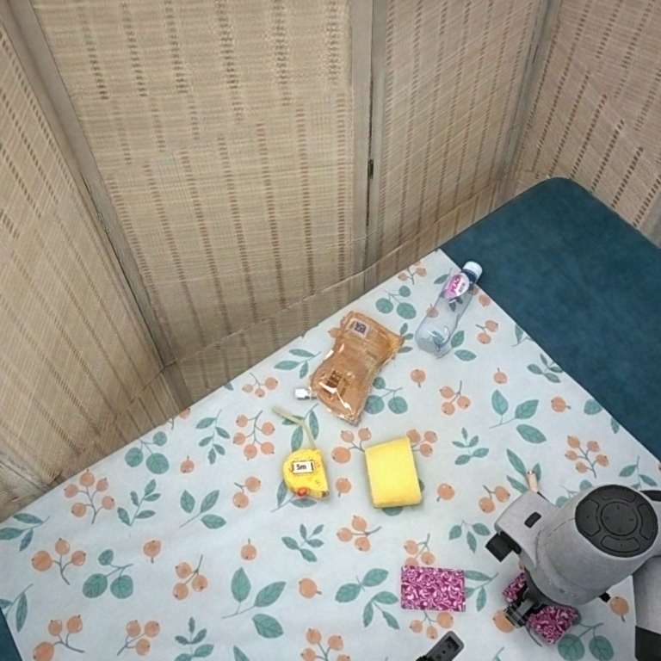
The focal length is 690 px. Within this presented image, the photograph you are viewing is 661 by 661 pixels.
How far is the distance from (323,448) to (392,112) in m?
0.57

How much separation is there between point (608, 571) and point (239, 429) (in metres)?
0.59

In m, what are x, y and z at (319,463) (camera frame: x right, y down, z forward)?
(-0.016, 0.196, 1.013)

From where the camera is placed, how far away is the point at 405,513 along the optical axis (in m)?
1.01

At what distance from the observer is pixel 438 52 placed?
3.776ft

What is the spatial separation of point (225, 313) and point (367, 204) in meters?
0.43

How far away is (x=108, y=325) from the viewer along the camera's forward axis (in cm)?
128.3

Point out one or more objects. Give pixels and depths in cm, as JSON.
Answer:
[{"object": "yellow tape measure", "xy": [296, 478], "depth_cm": 100.1}, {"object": "yellow sponge", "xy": [401, 488], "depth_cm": 99.6}, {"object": "clear plastic bottle", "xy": [438, 328], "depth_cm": 111.9}, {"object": "brown spout pouch", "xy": [361, 369], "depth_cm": 111.3}, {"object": "card", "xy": [447, 597], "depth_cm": 94.3}]

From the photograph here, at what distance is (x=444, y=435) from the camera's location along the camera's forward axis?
3.517 feet

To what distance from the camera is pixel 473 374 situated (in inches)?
44.40

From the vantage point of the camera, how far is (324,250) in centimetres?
137.7

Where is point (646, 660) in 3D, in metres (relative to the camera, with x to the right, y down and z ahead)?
(0.293, 0.306, 0.638)

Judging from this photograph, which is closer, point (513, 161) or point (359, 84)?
point (359, 84)

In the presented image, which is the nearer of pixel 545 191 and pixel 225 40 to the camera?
pixel 225 40

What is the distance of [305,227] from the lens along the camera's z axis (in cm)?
131.5

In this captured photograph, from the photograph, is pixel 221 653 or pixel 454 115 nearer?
pixel 221 653

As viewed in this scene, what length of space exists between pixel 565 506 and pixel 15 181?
0.80m

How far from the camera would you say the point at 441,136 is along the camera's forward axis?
1338 mm
